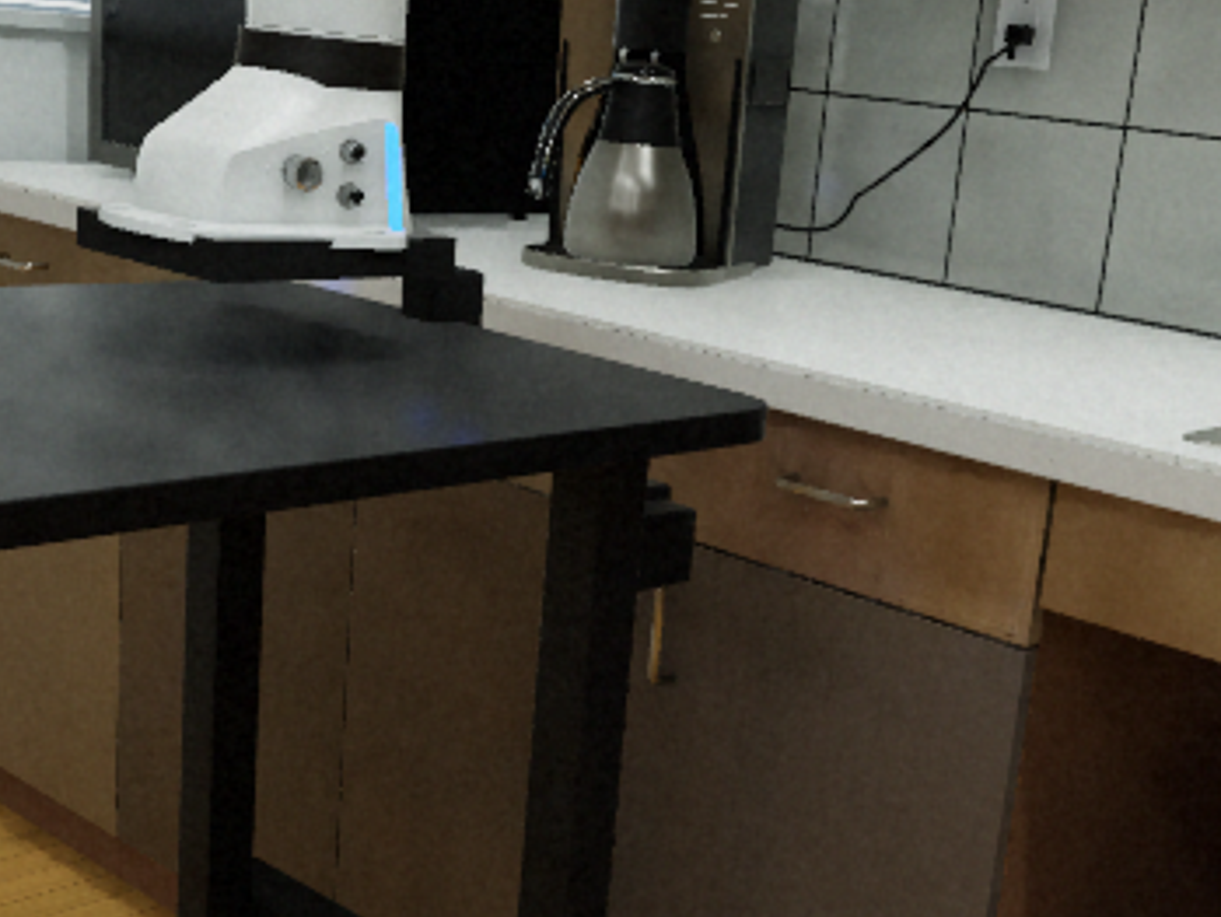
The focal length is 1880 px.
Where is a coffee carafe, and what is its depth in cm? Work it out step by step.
Position in the image: (641, 145)
Endpoints: (612, 77), (612, 262)
Span in the image = 262 − 77 = 185 px
True span ≈ 18.9 cm
Depth = focal length × true span ÷ span in the image = 1880 × 18.9 ÷ 185 = 192.1 cm
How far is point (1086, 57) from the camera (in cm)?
203.2
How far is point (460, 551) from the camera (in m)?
1.890
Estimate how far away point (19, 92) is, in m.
2.550
